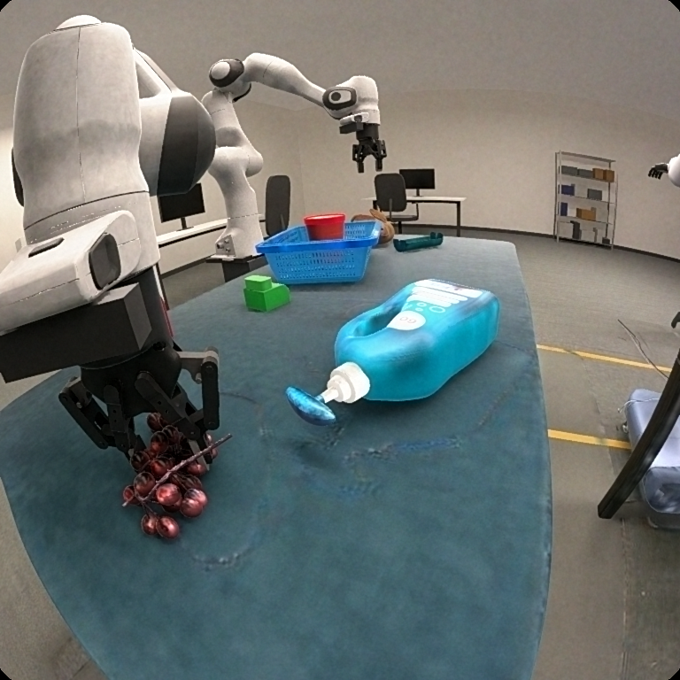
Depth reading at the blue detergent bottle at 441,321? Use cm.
about 30.6 cm
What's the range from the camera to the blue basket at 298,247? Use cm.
about 63.6 cm
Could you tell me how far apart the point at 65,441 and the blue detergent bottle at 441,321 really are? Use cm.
about 44.3 cm
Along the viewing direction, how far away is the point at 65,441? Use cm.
about 27.4 cm
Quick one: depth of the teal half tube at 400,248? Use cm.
about 94.9 cm
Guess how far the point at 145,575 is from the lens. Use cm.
about 15.4 cm
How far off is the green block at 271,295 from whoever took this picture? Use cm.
about 58.1 cm
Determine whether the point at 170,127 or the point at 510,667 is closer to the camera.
the point at 510,667
